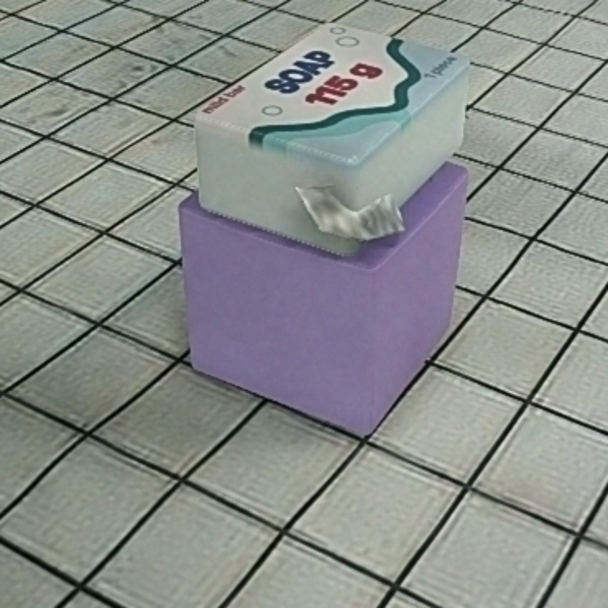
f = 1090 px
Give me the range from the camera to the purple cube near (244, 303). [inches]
13.6 in.

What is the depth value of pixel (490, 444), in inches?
13.7 in.

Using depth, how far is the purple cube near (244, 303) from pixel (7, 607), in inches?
4.5 in.

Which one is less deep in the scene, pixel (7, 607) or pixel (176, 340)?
Pixel (7, 607).

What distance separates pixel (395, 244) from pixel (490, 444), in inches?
3.0 in.

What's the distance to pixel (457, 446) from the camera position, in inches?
13.7 in.

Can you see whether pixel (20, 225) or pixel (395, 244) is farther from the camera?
Pixel (20, 225).

